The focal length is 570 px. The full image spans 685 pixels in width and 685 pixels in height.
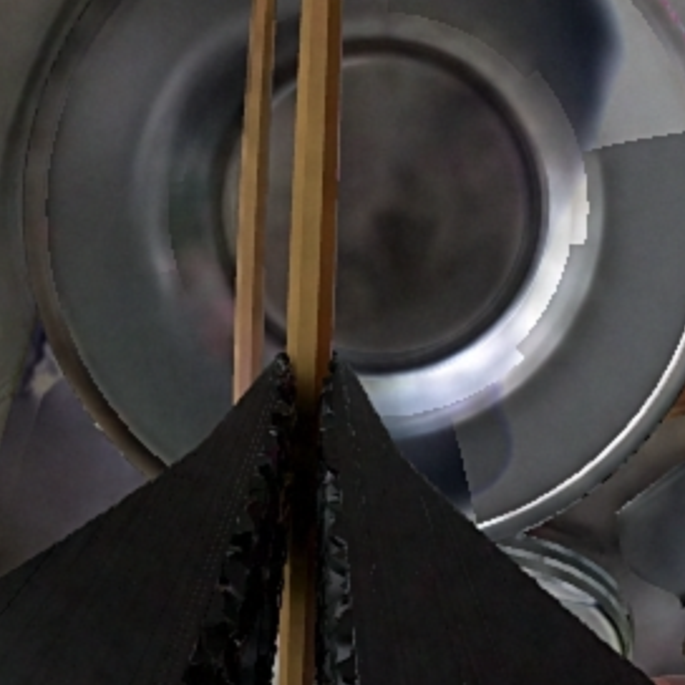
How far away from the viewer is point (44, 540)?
27.2 cm

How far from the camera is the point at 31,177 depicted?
0.145 m

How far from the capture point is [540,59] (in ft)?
0.538

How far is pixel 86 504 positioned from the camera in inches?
10.17

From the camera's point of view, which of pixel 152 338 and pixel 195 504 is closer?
pixel 195 504

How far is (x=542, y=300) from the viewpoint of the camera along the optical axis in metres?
0.197

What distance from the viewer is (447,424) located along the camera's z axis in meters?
0.204

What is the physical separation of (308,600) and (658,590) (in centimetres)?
23.4

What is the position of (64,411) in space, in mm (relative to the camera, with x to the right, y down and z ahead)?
(-125, 39, 243)

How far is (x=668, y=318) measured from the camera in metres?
0.150

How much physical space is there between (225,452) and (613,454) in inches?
5.13

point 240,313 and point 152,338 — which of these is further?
point 152,338

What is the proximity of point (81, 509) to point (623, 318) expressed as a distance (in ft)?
0.822

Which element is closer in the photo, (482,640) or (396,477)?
(482,640)

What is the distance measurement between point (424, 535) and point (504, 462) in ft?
0.460

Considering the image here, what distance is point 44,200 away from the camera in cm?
14.8

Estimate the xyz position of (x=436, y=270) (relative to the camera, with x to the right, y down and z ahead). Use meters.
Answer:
(0.034, -0.025, 0.202)
